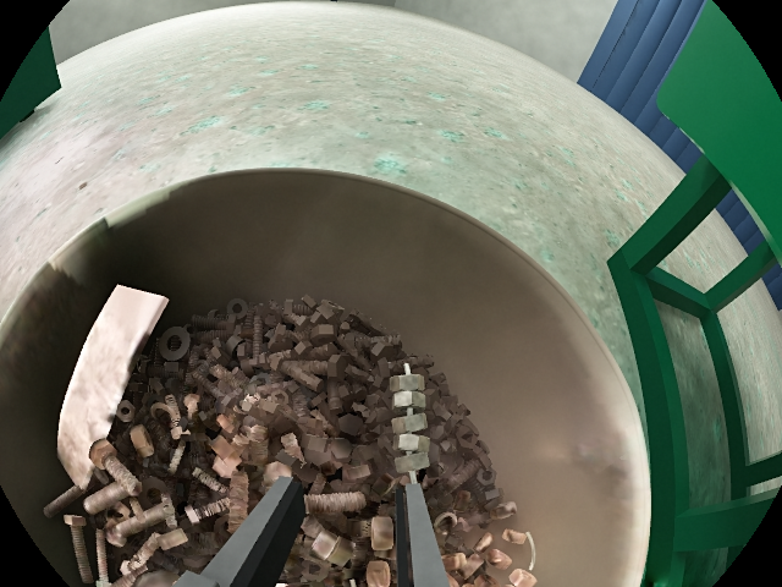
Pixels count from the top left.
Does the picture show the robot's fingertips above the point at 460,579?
yes
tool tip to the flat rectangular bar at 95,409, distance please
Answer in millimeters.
about 147 mm
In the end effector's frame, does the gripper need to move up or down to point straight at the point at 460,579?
down
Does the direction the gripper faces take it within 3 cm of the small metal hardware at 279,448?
no
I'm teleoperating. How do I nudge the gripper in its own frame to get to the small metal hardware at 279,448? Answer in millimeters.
left: 42 mm, down: 13 mm, forward: 55 mm
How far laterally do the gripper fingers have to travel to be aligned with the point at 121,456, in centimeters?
left: 14.2 cm
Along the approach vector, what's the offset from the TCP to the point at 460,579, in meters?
about 0.039 m
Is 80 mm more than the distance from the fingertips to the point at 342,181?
no
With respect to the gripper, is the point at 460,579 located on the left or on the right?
right
